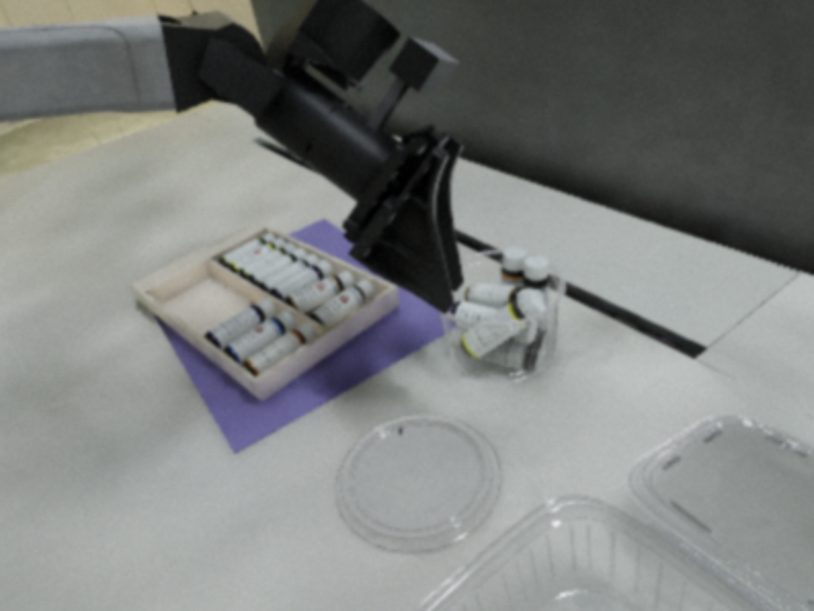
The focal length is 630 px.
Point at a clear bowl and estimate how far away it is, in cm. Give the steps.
Pixel: (495, 357)
Edges: (453, 359), (557, 310)
Span in pixels = √((557 - 453)² + (359 - 310)²) = 115 px
Real span ≈ 10.2 cm
Distance = focal length · real span / span in pixels = 630 · 10.2 / 115 = 55.9 cm
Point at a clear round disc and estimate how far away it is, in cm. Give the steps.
Pixel: (398, 493)
Edges: (336, 482), (499, 482)
Span in pixels = 499 - 336 = 163 px
Real span ≈ 12.2 cm
Distance = focal length · real span / span in pixels = 630 · 12.2 / 163 = 47.2 cm
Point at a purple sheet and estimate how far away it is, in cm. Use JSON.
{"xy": [269, 415], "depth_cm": 56.0}
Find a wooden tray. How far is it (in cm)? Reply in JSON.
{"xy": [177, 298], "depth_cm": 75.8}
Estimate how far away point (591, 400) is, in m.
0.511
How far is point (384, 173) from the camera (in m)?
0.445
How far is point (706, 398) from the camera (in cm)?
49.2
